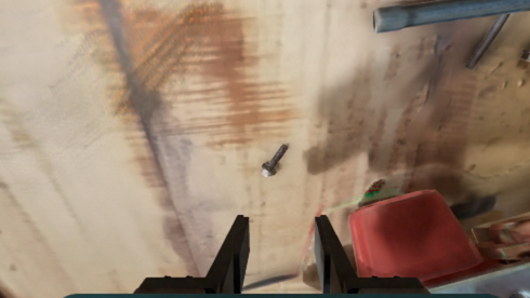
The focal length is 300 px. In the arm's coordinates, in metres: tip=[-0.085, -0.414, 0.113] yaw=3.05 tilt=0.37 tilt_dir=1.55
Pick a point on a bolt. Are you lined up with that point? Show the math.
Bolt: pixel (268, 167)
Spot straight below the gripper: (279, 167)
Gap right in the image ≈ -0.009 m
Gap up in the image ≈ 0.005 m
Image right, in the arm's axes = (cos(yaw), sin(yaw)) = (cos(3.05), sin(3.05)) = (-0.996, 0.091)
Image up, in the arm's axes = (-sin(yaw), cos(yaw)) = (-0.091, -0.996)
Move = gap right × image right + gap up × image up = -0.009 × (-0.996, 0.091) + 0.005 × (-0.091, -0.996) = (0.009, -0.006) m
New position = tip + move = (-0.085, -0.414) + (0.009, -0.006) = (-0.076, -0.420) m
Distance to move = √(0.009² + (-0.006)²) = 0.011 m
Lined up (within 0.02 m)? 0.011 < 0.02, so yes
